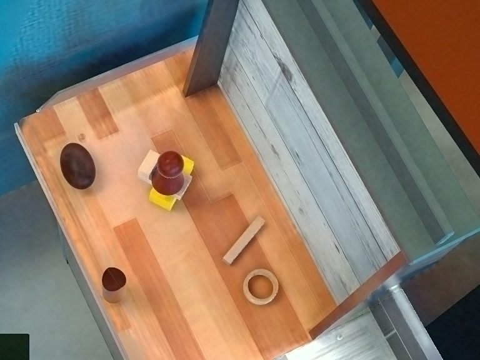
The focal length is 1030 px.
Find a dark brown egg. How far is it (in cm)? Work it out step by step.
Pixel: (83, 164)
Edges: (66, 144), (88, 188)
Apparent size = √((88 - 66)² + (188 - 144)²) = 49 px
Physical size ≈ 5.8 cm
Distance from the camera = focal length · physical size / apparent size = 1030 · 5.8 / 49 = 121.9 cm
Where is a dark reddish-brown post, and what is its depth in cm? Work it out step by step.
Pixel: (110, 294)
Edges: (102, 285), (126, 285)
Apparent size = 126 - 102 = 24 px
Physical size ≈ 2.7 cm
Distance from the camera = focal length · physical size / apparent size = 1030 · 2.7 / 24 = 115.9 cm
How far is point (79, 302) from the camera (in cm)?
172.5
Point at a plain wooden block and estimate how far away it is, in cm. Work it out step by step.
Pixel: (151, 157)
Edges: (144, 180), (152, 150)
Apparent size = √((152 - 144)² + (180 - 150)²) = 31 px
Physical size ≈ 3.8 cm
Distance from the camera = focal length · physical size / apparent size = 1030 · 3.8 / 31 = 126.3 cm
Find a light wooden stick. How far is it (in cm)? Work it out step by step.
Pixel: (259, 220)
Edges: (225, 262), (262, 218)
Apparent size = √((262 - 225)² + (262 - 218)²) = 57 px
Physical size ≈ 7.1 cm
Distance from the camera = focal length · physical size / apparent size = 1030 · 7.1 / 57 = 128.3 cm
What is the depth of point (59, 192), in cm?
122.3
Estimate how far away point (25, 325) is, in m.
1.703
